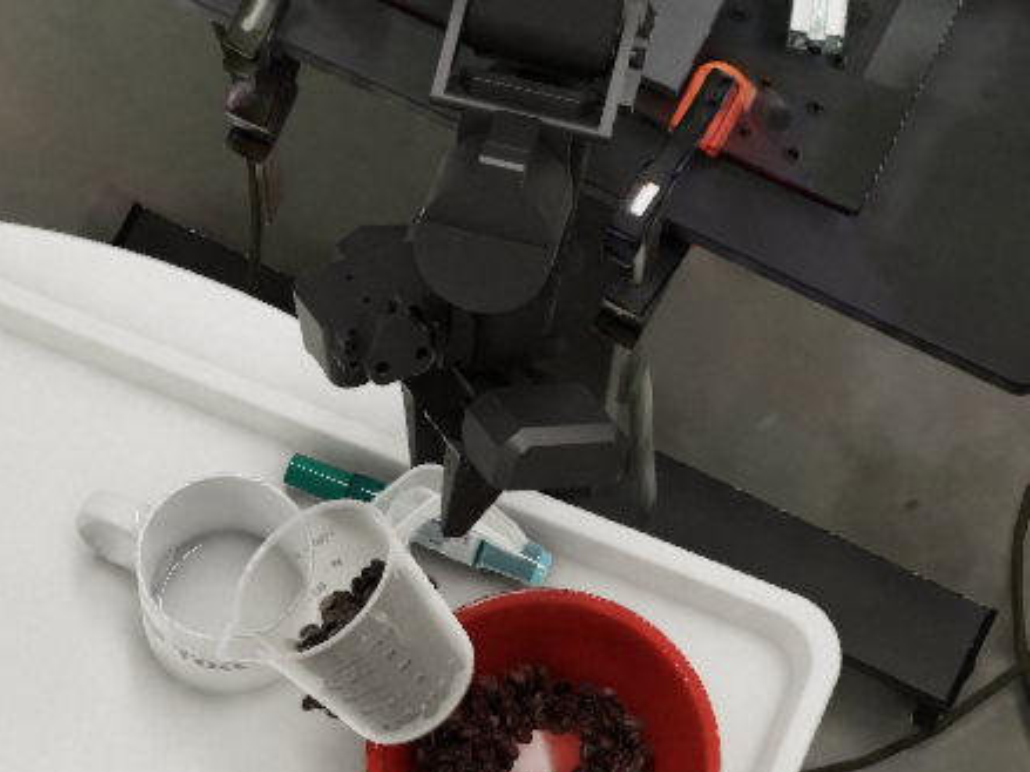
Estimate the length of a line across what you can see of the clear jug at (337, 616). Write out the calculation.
Physical size: about 10.3 cm
Endpoints: (319, 504), (357, 732)
Apparent size = sqrt((357 - 319)^2 + (732 - 504)^2) = 231 px
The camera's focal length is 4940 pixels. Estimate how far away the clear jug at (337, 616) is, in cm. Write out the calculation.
Depth = focal length * physical size / apparent size = 4940 * 10.3 / 231 = 220.3 cm
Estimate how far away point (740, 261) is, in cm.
227.9
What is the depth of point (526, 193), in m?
1.984
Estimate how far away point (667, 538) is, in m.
3.033
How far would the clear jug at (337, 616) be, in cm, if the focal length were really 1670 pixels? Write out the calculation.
Depth = focal length * physical size / apparent size = 1670 * 10.3 / 231 = 74.5 cm
